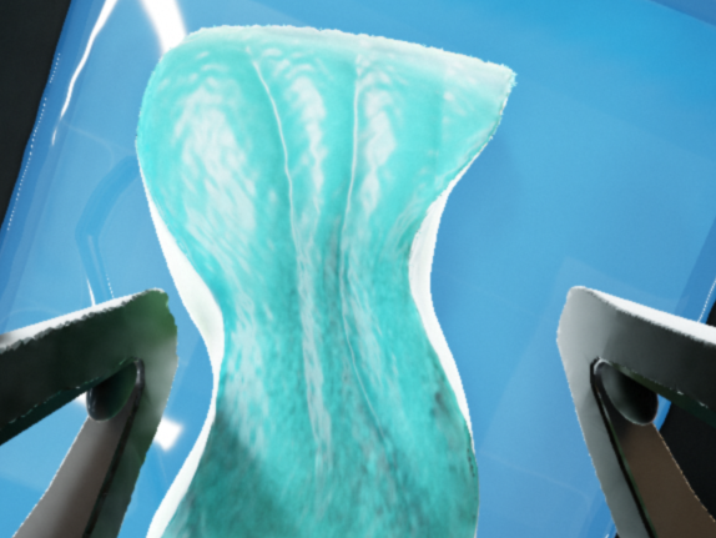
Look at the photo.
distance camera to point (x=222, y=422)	0.082 meters
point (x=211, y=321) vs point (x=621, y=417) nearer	point (x=621, y=417)
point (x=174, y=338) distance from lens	0.088 meters
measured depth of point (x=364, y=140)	0.078 meters
